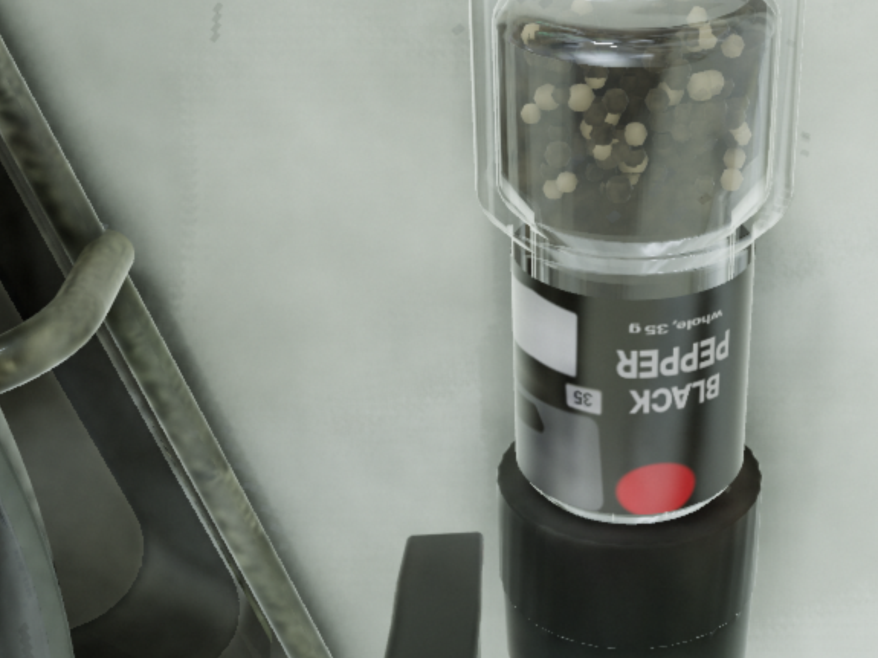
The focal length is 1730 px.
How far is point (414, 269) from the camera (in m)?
0.273
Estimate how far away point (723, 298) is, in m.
0.239
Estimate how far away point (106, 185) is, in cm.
26.2
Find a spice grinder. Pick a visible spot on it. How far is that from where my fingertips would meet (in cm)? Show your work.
Where the fingertips would meet: at (779, 613), depth: about 16.8 cm
Spice grinder: at (591, 109), depth: about 21.6 cm
Forward = object depth - fingertip depth = 21.6 - 16.8 = 4.8 cm
Right of the fingertips: about -1.6 cm
Down from the fingertips: about -5.8 cm
Distance = sqrt(forward^2 + right^2 + down^2) = sqrt(4.8^2 + (-1.6)^2 + (-5.8)^2) = 7.7 cm
